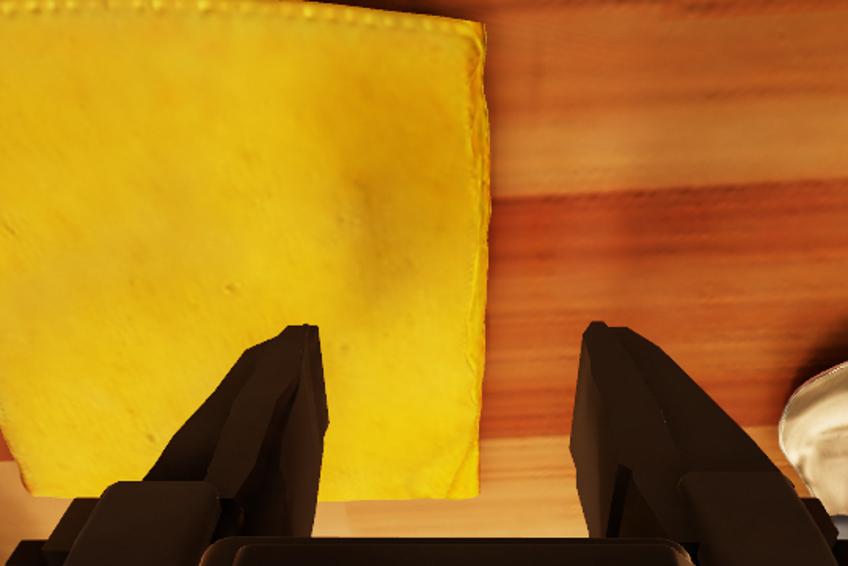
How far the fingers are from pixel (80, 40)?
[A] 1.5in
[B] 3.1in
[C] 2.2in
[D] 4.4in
[B]
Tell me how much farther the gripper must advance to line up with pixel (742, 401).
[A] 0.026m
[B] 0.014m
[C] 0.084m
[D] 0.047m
[A]
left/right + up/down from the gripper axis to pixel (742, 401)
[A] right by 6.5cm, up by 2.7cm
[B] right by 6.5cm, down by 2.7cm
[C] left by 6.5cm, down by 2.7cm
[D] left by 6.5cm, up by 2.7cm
[B]
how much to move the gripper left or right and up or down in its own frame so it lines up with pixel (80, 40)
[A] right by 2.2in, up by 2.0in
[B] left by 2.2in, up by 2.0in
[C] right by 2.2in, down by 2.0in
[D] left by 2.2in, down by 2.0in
[B]
